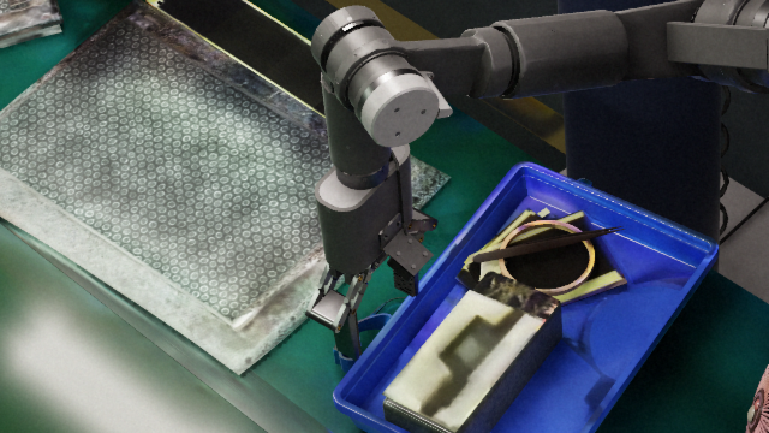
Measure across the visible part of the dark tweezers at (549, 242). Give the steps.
True size ~ 13.7 cm
Edges: (473, 258), (624, 228)
Size in the image = sqrt((624 - 473)**2 + (258 - 228)**2) = 154 px
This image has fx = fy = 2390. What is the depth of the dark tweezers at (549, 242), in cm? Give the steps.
Depth = focal length * true size / size in the image = 2390 * 13.7 / 154 = 212.6 cm
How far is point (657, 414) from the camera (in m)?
2.039
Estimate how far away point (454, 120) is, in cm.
228.2
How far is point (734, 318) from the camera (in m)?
2.098
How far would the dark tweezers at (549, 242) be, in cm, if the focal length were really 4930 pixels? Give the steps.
Depth = focal length * true size / size in the image = 4930 * 13.7 / 154 = 438.6 cm
